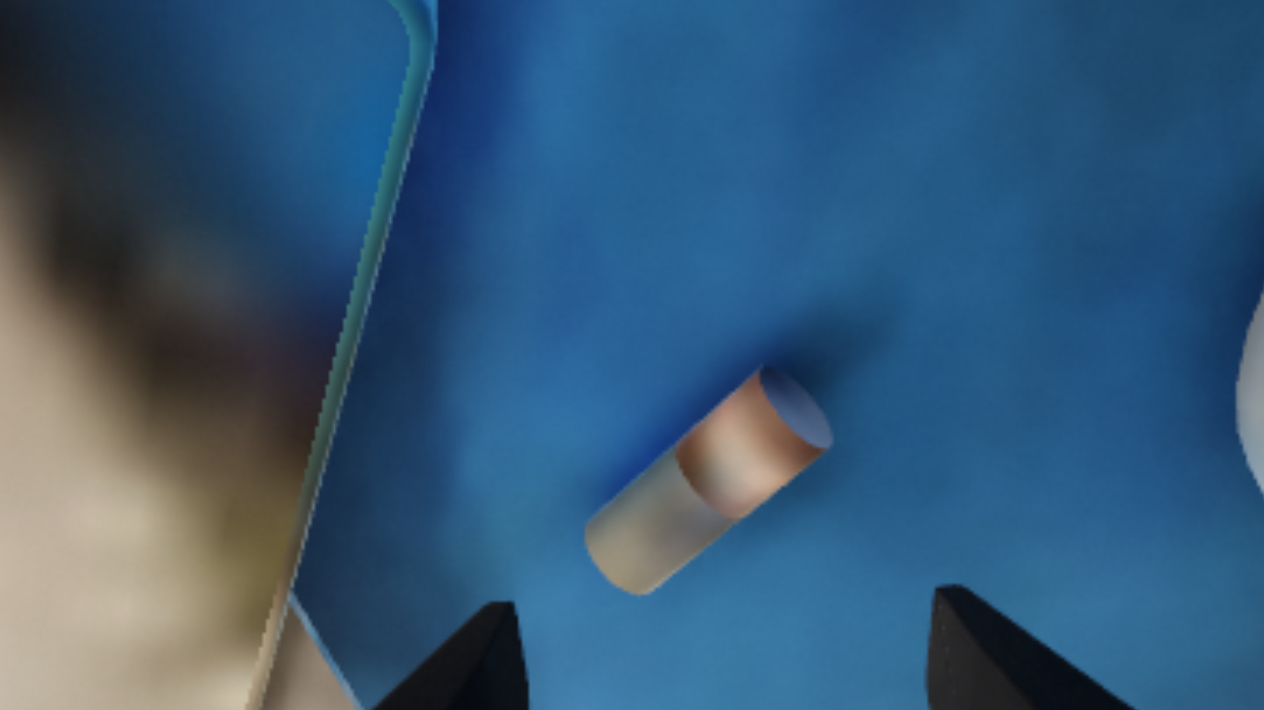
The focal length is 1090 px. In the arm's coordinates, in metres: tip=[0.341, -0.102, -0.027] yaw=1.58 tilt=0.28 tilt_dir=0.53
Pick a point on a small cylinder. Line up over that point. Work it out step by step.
Small cylinder: pixel (691, 473)
Where the gripper would land: (665, 375)
Error right in the image ≈ 0.002 m
Error up in the image ≈ -0.008 m
Image right, in the arm's axes = (cos(yaw), sin(yaw)) = (cos(1.58), sin(1.58)) = (-0.009, 1.000)
Image up, in the arm's axes = (-sin(yaw), cos(yaw)) = (-1.000, -0.009)
Move = error right · image right + error up · image up = 0.002 · (-0.009, 1.000) + (-0.008) · (-1.000, -0.009) = (0.008, 0.002) m
New position = tip + move = (0.341, -0.102) + (0.008, 0.002) = (0.349, -0.100) m
Distance to move = √(0.008² + 0.002²) = 0.008 m
Lined up already (within 0.02 m)? 0.008 < 0.02, so yes
